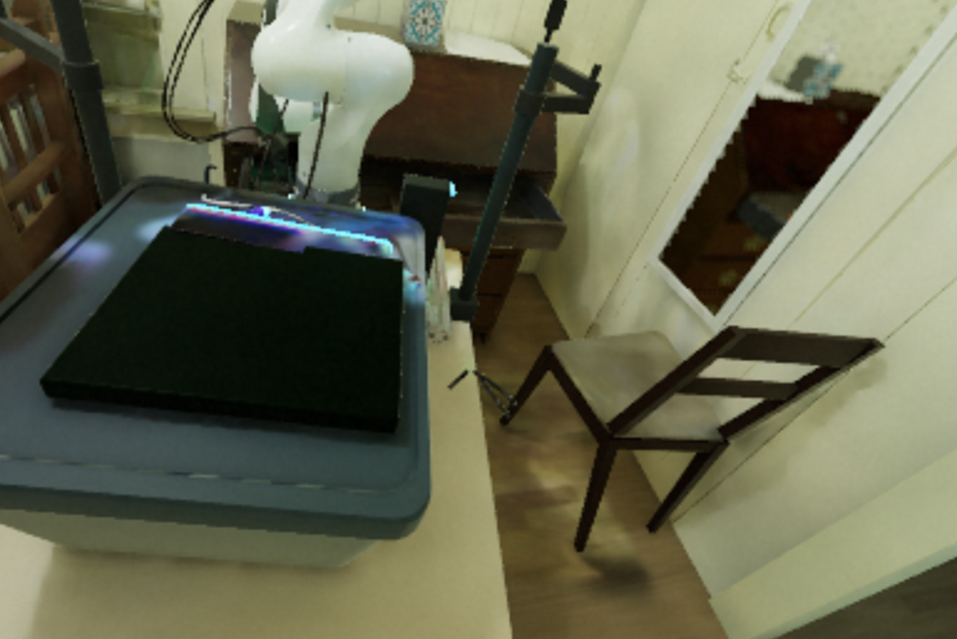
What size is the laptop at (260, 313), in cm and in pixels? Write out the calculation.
True size ≈ 27.3 cm
Opposite edges: (107, 297), (402, 328)
Size in the image = √((402 − 107)² + (328 − 297)²) = 297 px
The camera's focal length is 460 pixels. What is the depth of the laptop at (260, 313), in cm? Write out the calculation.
Depth = focal length × true size / size in the image = 460 × 27.3 / 297 = 42.3 cm
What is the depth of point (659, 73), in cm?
163.0
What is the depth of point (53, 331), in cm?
40.9
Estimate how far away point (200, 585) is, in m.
0.485
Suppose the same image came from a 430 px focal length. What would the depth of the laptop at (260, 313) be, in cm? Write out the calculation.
Depth = focal length × true size / size in the image = 430 × 27.3 / 297 = 39.5 cm
